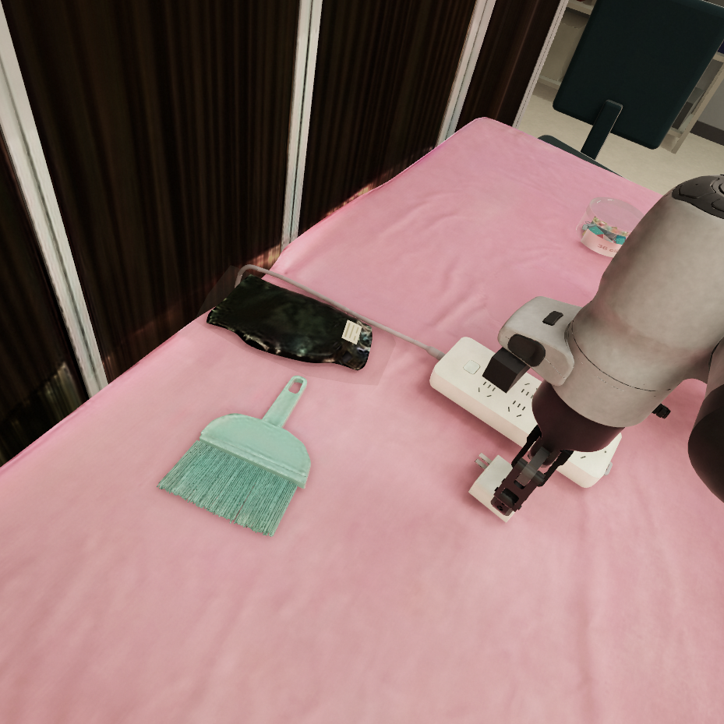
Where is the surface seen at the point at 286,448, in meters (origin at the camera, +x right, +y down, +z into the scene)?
(-0.081, 0.093, 0.570)

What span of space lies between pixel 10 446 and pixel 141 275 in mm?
467

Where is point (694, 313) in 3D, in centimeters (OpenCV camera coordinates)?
(20.1, -2.9, 32.2)

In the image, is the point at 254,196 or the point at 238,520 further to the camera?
the point at 254,196

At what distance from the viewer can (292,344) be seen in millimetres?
661

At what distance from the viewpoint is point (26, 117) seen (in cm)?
78.6

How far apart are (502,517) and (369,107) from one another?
1086mm

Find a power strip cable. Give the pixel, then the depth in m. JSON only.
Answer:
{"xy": [432, 350], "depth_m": 0.695}

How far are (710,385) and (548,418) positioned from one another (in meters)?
0.137

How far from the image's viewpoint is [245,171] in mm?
1171

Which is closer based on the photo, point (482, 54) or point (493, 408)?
point (493, 408)

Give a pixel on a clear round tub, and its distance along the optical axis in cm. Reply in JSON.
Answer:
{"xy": [595, 238], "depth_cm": 95.2}

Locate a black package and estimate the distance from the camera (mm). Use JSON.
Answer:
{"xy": [331, 354], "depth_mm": 662}

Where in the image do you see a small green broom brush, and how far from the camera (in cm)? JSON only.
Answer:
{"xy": [276, 466], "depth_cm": 55.0}

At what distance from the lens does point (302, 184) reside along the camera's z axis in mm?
1315

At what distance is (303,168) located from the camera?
1.282 meters

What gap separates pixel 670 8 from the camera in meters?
1.608

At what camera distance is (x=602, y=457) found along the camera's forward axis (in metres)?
0.611

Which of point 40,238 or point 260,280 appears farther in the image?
point 40,238

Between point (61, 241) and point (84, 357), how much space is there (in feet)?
0.919

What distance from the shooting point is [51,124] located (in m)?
0.827
